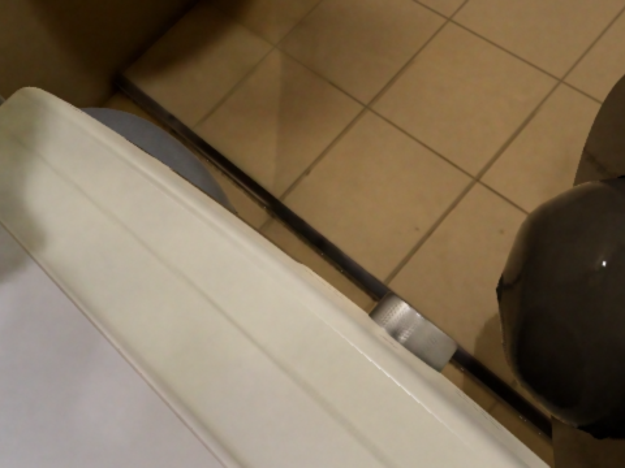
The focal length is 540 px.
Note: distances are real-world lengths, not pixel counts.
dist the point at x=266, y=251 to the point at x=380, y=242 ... 839 millimeters.
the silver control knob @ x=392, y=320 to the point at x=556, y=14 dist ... 1195 millimeters.
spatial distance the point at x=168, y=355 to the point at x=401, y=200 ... 912 millimeters.
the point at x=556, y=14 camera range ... 1232 millimeters.
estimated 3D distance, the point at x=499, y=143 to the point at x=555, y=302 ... 671 millimeters.
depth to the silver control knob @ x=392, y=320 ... 304 millimeters.
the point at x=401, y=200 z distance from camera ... 1141 millimeters.
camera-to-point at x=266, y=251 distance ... 294 millimeters.
